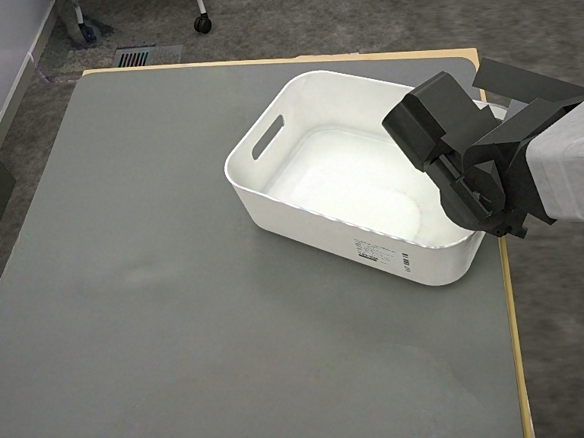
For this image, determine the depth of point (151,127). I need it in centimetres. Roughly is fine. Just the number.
88
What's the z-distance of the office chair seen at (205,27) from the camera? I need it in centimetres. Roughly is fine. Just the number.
223
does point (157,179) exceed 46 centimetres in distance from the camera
Yes
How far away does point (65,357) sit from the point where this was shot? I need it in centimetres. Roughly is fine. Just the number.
68
